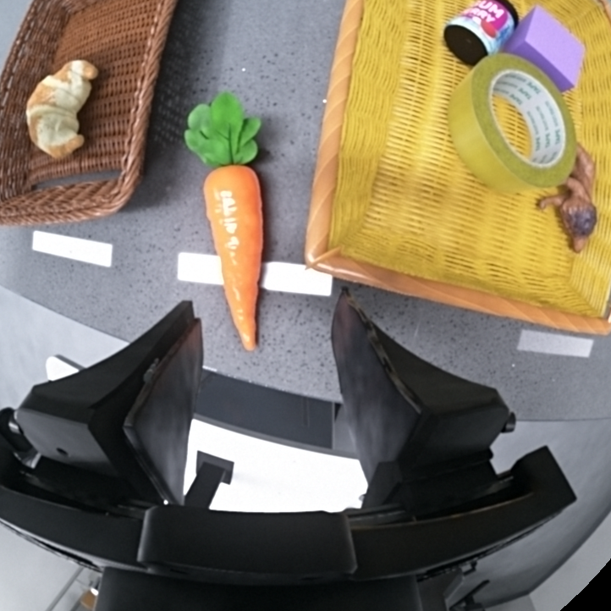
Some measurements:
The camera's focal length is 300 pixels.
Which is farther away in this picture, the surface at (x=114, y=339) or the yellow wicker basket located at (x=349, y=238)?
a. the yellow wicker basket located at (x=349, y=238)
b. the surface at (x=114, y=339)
b. the surface at (x=114, y=339)
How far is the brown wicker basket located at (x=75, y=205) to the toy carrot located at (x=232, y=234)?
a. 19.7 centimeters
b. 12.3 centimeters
b. 12.3 centimeters
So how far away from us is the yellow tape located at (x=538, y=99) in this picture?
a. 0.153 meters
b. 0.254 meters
a. 0.153 meters
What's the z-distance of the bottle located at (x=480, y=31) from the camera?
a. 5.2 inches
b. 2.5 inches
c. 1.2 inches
a. 5.2 inches
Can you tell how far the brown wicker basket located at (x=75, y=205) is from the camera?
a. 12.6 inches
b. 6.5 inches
b. 6.5 inches
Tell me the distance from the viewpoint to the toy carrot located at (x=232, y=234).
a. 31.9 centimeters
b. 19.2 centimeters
b. 19.2 centimeters
